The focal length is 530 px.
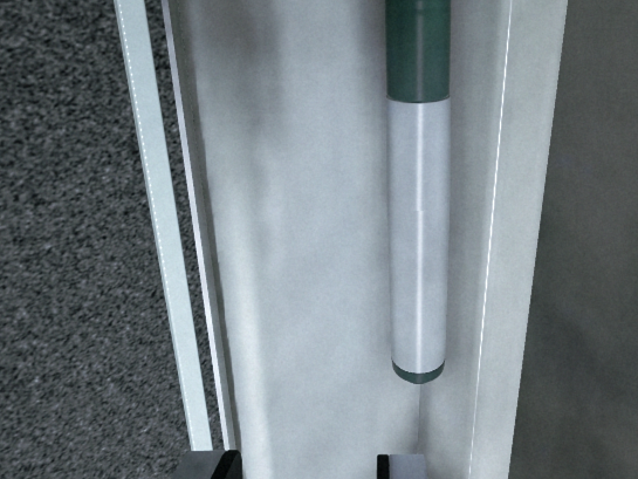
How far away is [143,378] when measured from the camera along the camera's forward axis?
0.942m

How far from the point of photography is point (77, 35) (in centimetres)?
68.4

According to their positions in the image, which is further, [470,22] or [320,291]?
[320,291]

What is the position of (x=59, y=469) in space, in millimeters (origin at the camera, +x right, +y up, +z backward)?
(-392, -345, -934)

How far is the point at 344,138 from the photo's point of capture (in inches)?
5.56

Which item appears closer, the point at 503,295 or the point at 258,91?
the point at 258,91

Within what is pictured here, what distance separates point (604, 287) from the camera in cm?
45.7

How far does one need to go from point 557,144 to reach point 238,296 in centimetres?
40.3

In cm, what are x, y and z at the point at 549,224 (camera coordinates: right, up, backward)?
(22.3, 1.5, -49.0)

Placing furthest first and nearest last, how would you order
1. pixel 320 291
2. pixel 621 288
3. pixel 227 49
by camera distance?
pixel 621 288, pixel 320 291, pixel 227 49

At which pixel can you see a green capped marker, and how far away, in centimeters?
(413, 129), 13.3 centimeters

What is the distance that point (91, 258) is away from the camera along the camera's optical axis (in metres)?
0.815

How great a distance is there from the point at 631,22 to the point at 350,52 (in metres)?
0.344

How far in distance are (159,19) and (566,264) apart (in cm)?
59.7

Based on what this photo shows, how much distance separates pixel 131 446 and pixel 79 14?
2.271ft

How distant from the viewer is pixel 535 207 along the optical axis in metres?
0.153

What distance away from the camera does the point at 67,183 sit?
0.755m

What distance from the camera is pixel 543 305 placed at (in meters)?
0.529
